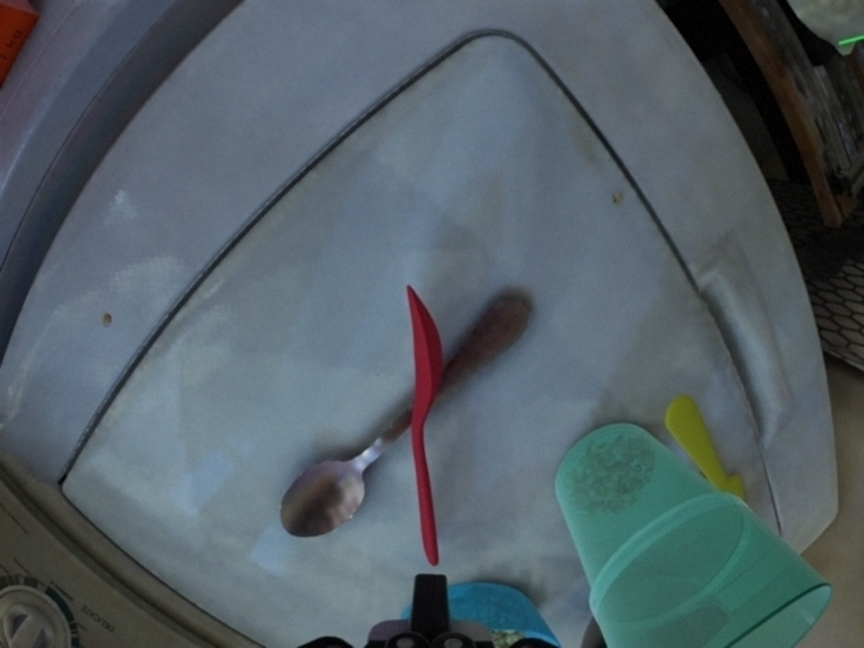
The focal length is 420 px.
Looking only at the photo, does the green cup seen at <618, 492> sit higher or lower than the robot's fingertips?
Higher.
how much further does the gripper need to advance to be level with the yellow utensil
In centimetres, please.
~8.7 cm.
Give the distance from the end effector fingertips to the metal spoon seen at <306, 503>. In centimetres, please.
~10.1 cm.
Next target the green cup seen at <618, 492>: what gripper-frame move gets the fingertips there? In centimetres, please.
8.2 cm right; 2.7 cm up; 2.8 cm forward.
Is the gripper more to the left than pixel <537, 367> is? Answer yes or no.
Yes.
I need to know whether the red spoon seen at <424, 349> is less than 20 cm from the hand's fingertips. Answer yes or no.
Yes.
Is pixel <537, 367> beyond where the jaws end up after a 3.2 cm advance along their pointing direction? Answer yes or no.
Yes.
